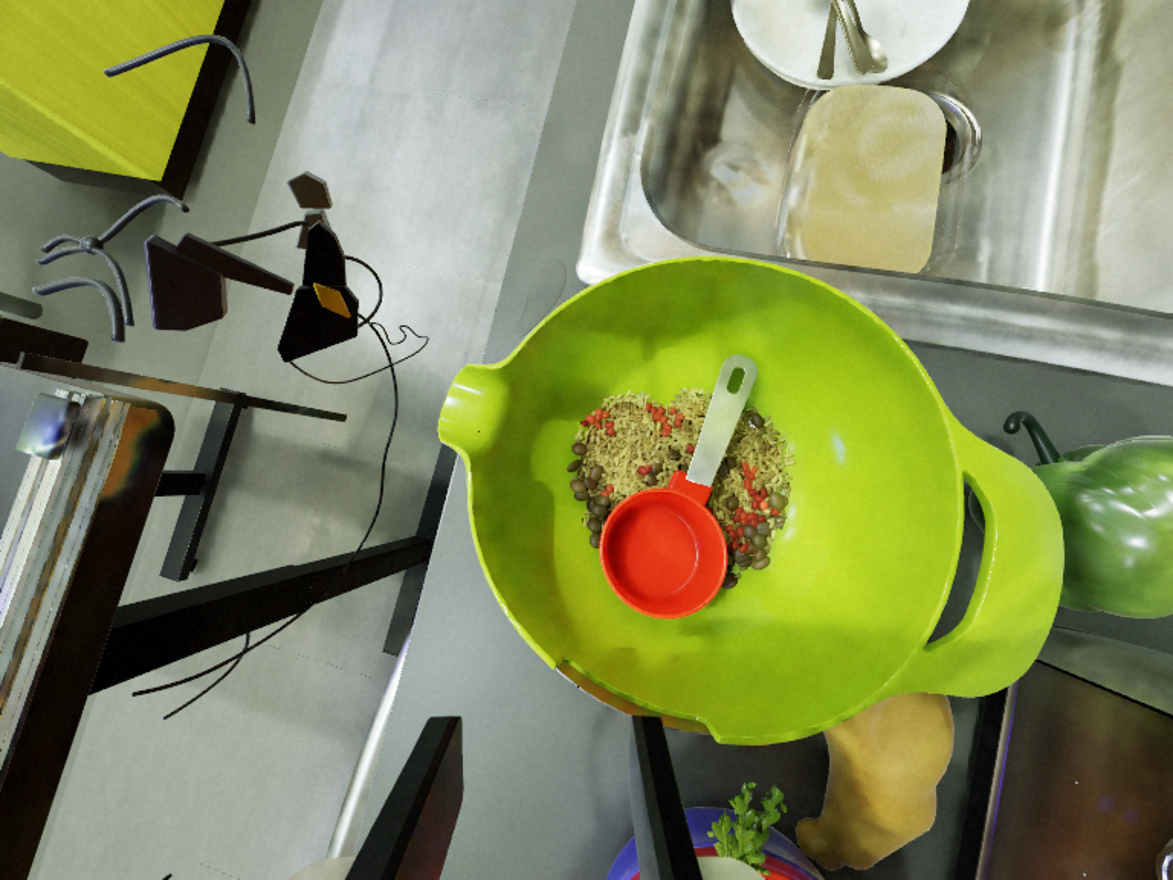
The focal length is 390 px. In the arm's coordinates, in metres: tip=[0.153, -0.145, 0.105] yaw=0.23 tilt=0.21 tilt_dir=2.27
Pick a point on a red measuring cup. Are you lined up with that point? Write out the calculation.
Red measuring cup: at (671, 570)
Going straight down, the gripper lands at: (590, 602)
Offset right in the picture ≈ 0.043 m
Offset up in the picture ≈ 0.014 m
Picture right, in the arm's axes = (cos(yaw), sin(yaw)) = (cos(0.23), sin(0.23)) = (0.974, 0.228)
Picture up, in the arm's axes = (-sin(yaw), cos(yaw)) = (-0.228, 0.974)
Move = offset right × picture right + offset up × picture up = 0.043 × (0.974, 0.228) + 0.014 × (-0.228, 0.974) = (0.039, 0.023) m
New position = tip + move = (0.153, -0.145) + (0.039, 0.023) = (0.192, -0.122) m
Distance to move = √(0.039² + 0.023²) = 0.045 m
Lined up (within 0.02 m)? 0.045 ≥ 0.02, so no
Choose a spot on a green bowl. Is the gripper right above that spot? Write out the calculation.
Green bowl: at (889, 518)
Going straight down, the gripper lands at: (590, 602)
Offset right in the picture ≈ 0.136 m
Offset up in the picture ≈ 0.045 m
Picture right, in the arm's axes = (cos(yaw), sin(yaw)) = (cos(0.23), sin(0.23)) = (0.974, 0.228)
Picture up, in the arm's axes = (-sin(yaw), cos(yaw)) = (-0.228, 0.974)
Move = offset right × picture right + offset up × picture up = 0.136 × (0.974, 0.228) + 0.045 × (-0.228, 0.974) = (0.122, 0.075) m
New position = tip + move = (0.153, -0.145) + (0.122, 0.075) = (0.275, -0.070) m
Distance to move = √(0.122² + 0.075²) = 0.143 m
Lined up (within 0.02 m)? 0.143 ≥ 0.02, so no
